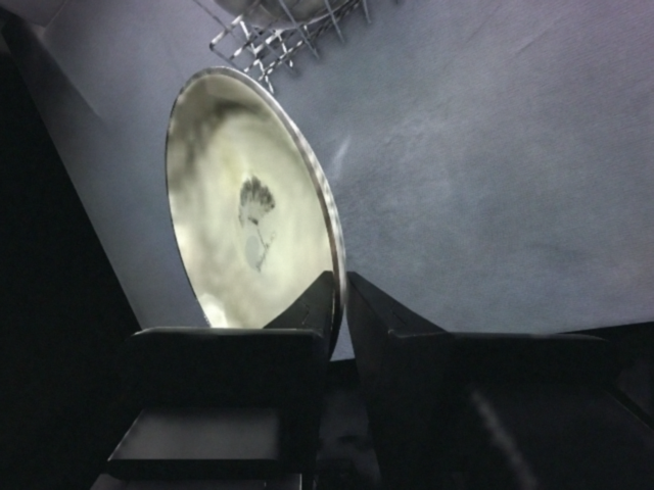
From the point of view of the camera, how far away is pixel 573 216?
21.9 cm

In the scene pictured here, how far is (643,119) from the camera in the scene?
193 mm

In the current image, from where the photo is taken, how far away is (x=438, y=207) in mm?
248

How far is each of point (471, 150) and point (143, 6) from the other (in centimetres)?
41.7

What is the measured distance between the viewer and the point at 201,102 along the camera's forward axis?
0.14 m

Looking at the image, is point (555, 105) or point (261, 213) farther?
point (555, 105)

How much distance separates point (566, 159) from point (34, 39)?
2.269 feet

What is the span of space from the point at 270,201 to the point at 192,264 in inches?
4.49

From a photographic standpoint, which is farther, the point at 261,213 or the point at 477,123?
the point at 477,123

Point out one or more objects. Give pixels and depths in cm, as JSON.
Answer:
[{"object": "wire dish rack", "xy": [226, 31], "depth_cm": 17.3}]

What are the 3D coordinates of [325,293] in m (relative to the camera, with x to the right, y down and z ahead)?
(-0.001, 0.016, 0.080)

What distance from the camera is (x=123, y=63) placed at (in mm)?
318

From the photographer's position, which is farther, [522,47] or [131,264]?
[131,264]

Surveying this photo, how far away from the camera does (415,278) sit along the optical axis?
27.1 cm

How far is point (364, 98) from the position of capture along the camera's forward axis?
24.6 cm

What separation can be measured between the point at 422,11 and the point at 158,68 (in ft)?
1.02

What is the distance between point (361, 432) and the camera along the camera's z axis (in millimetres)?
347

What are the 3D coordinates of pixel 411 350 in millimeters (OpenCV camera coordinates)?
(17, 21, 48)
